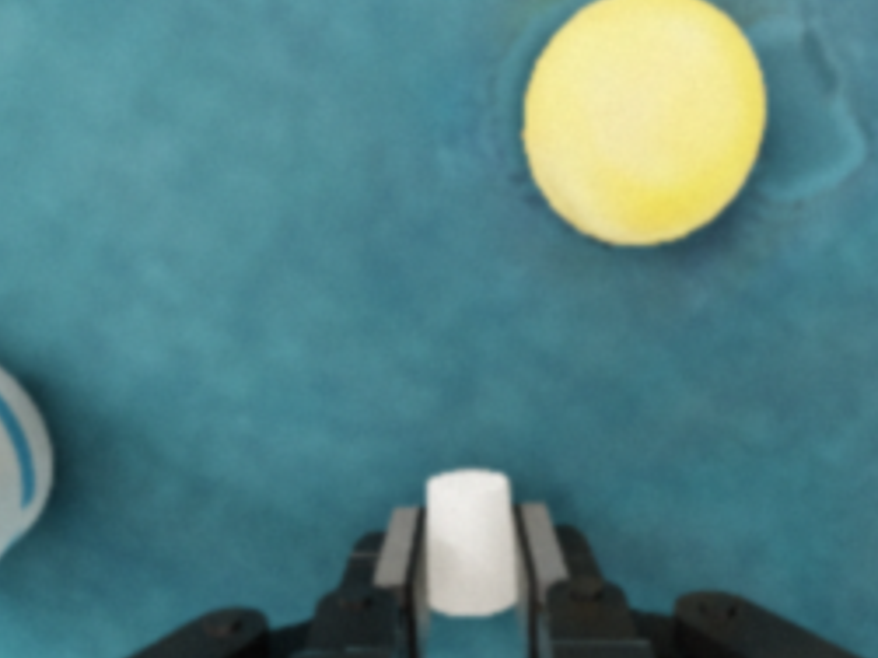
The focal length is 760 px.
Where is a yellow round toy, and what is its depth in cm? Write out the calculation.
Position in the image: (596, 138)
Edge pixels: (525, 117), (765, 117)
Span in the image = 765 − 525 = 240 px
Physical span ≈ 4.4 cm
Distance = focal length × physical span ÷ span in the image = 760 × 4.4 ÷ 240 = 13.9 cm
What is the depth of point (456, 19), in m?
0.150
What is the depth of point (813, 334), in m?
0.167
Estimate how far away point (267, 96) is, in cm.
15.3
